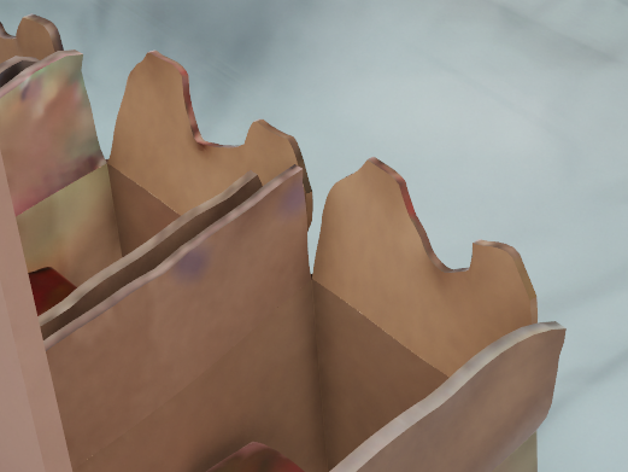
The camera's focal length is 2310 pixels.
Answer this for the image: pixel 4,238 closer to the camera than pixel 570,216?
yes
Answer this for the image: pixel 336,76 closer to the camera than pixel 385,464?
no
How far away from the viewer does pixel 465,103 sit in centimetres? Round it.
approximately 116 cm
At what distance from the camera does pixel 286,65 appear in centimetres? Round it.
approximately 119 cm
